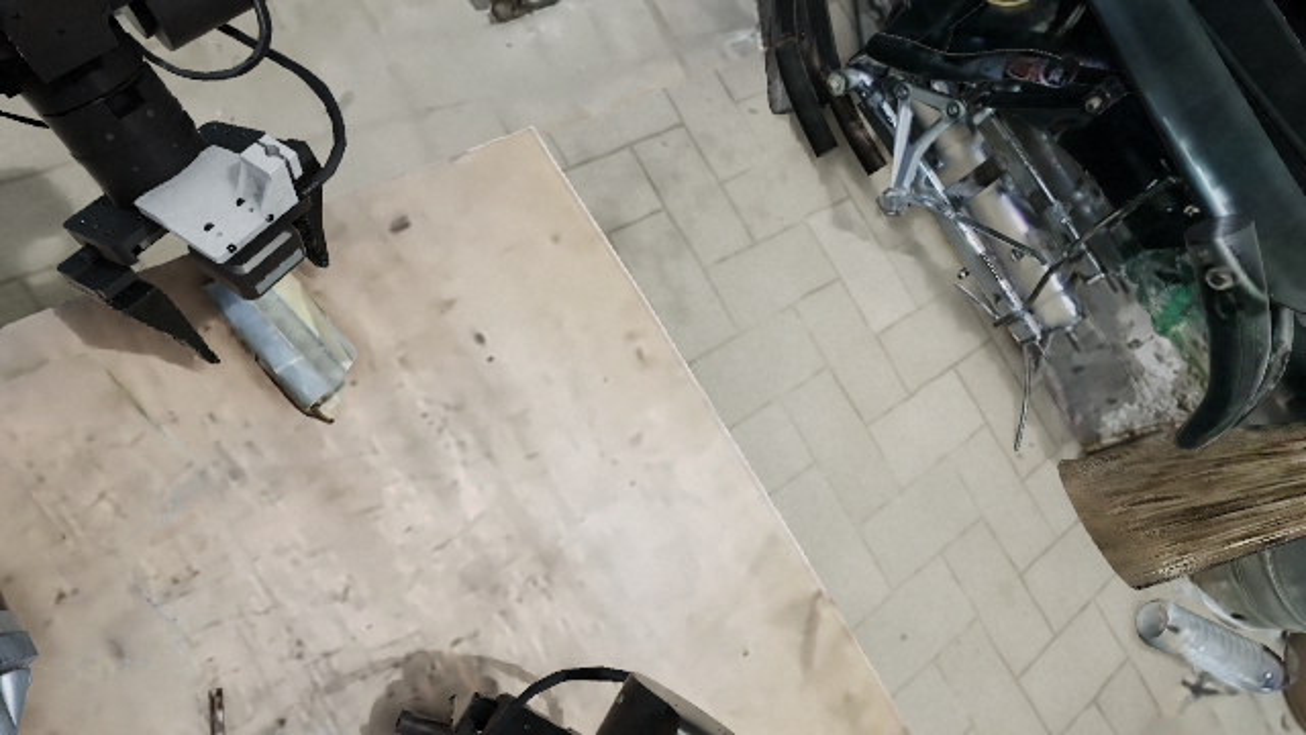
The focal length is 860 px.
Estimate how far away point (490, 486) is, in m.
0.587
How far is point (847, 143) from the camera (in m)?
1.462
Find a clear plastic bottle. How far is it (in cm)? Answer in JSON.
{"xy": [1247, 662], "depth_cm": 138.5}
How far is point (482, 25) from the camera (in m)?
1.245
